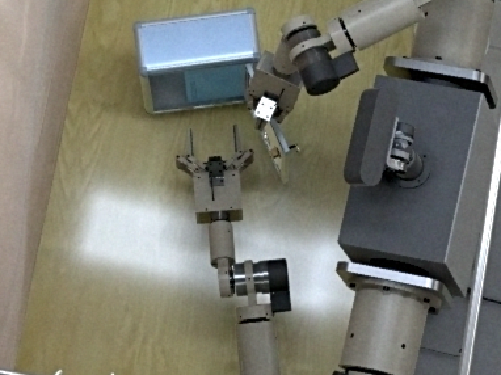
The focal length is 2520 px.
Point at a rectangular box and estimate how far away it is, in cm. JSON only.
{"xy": [201, 41], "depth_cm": 434.2}
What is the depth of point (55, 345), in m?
4.50
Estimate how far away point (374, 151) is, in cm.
385.6
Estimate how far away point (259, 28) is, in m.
4.64
